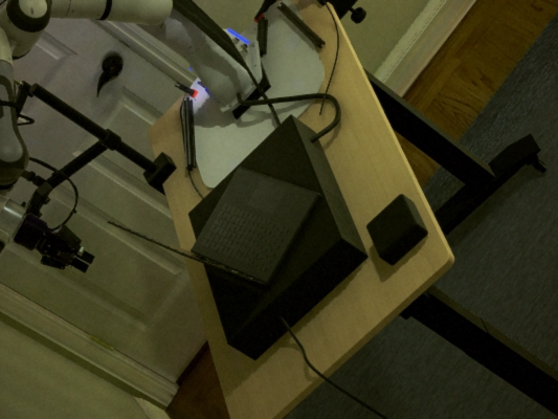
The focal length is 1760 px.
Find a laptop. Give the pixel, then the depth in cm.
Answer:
(263, 238), 389.1 cm

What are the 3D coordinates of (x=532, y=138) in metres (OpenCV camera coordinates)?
(0.711, -0.198, 4.935)

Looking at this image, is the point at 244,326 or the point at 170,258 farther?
the point at 170,258

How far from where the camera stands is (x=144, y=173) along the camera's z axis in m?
4.54

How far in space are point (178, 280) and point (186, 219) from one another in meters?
1.20

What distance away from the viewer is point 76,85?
511.9 cm

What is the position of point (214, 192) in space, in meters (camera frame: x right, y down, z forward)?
(-0.153, -0.041, 4.155)

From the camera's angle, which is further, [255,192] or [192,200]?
[192,200]

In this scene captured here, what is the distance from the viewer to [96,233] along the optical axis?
17.503ft

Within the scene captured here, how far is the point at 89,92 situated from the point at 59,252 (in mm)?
1299

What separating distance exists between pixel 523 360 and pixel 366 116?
657 millimetres

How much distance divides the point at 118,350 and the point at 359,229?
6.129 feet

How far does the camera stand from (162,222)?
17.777 feet

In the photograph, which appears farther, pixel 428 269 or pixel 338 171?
pixel 338 171

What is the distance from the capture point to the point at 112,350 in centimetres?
550.5

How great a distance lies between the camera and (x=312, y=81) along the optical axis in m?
4.24

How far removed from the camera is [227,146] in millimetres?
4371

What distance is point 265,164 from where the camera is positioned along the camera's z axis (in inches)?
159.70
